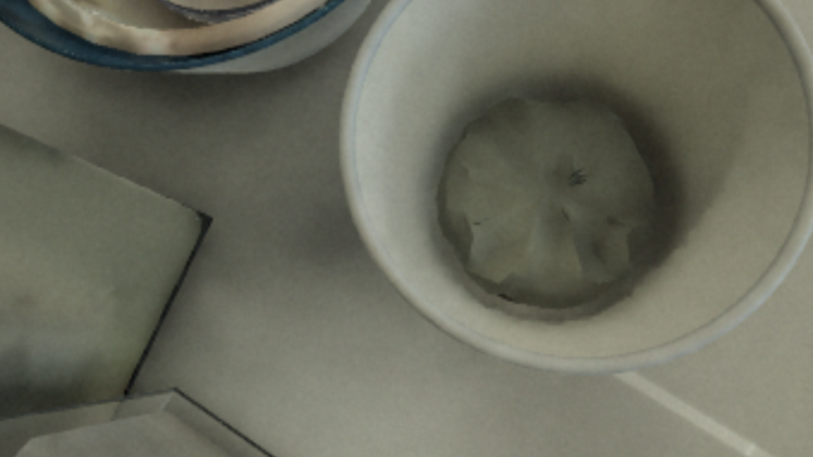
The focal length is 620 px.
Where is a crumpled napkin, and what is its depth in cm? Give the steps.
Location: (584, 180)
Edges: (435, 202), (659, 202)
Apparent size = 659 - 435 = 224 px
True size ≈ 6.0 cm
Depth = focal length * true size / apparent size = 620 * 6.0 / 224 = 16.6 cm
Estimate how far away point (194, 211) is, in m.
0.245
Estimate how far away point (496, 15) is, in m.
0.144
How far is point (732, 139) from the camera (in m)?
0.136
